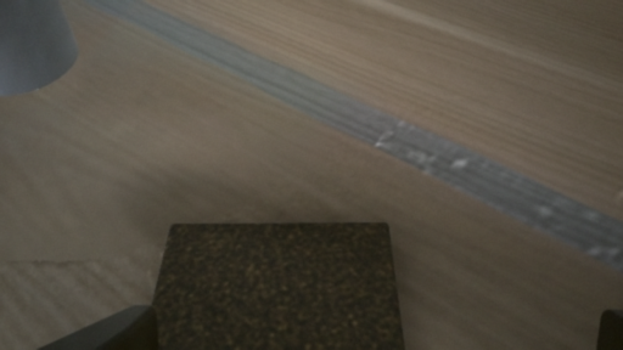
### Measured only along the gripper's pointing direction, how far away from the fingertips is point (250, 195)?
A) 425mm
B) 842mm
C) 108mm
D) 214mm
C

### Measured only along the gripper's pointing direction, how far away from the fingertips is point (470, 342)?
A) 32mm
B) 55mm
B

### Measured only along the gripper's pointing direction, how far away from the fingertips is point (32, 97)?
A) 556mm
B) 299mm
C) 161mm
C

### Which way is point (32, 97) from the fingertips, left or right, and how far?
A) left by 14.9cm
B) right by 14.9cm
A

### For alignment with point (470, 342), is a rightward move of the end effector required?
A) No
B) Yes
B

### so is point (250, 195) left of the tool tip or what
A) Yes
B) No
A

